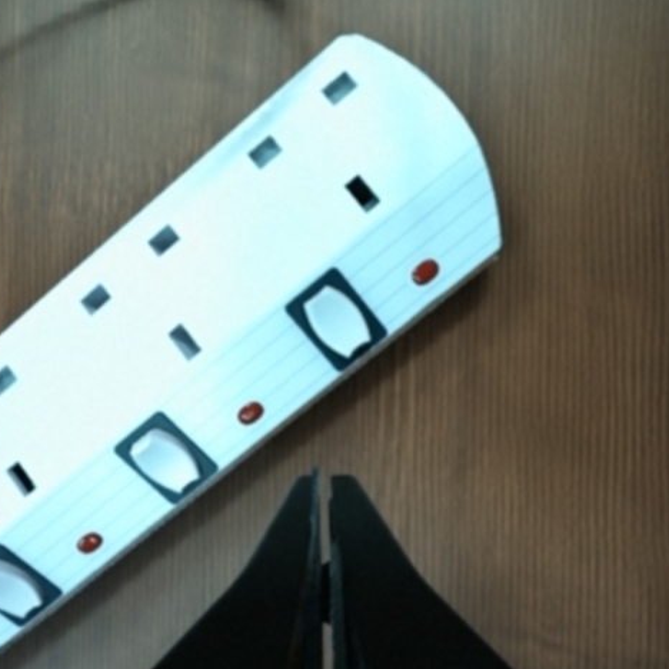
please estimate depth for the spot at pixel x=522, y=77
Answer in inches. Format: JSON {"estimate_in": 5.3}
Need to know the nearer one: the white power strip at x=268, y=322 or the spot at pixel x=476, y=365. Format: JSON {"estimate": "white power strip at x=268, y=322"}
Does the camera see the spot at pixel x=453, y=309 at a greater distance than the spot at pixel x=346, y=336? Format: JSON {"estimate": true}
